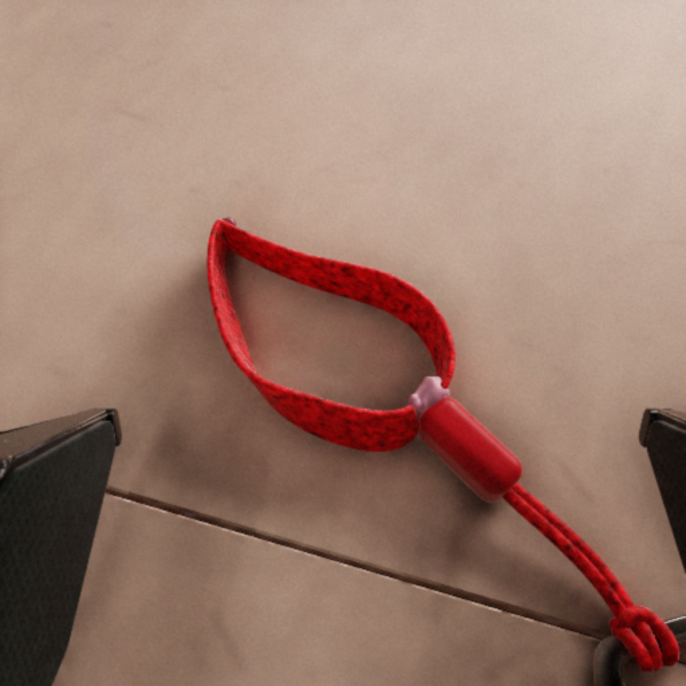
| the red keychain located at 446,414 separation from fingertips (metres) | 0.013 |
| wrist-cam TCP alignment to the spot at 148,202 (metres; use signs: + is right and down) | [-0.044, -0.016] |
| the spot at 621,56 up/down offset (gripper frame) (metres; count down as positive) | -0.039 |
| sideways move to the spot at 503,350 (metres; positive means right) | +0.023 |
